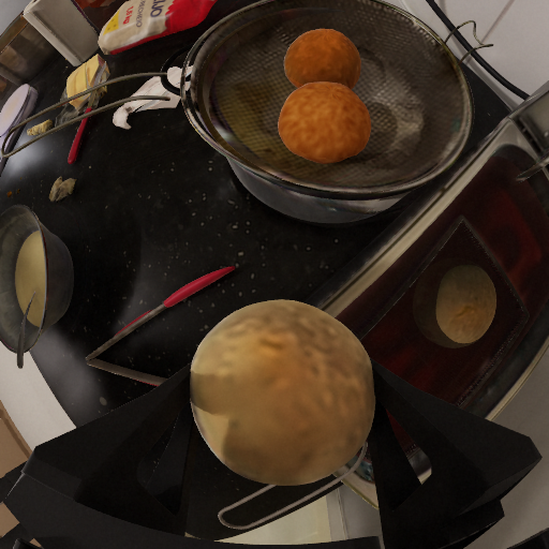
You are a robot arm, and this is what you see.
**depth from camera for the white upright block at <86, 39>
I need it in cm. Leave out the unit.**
29.0

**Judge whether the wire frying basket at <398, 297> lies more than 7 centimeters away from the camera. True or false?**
True

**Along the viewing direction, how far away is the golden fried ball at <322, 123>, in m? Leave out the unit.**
0.177

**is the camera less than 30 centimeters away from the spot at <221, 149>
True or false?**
True

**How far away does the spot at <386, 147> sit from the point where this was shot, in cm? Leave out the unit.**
22.2

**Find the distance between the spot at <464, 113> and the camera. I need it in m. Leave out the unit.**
0.163

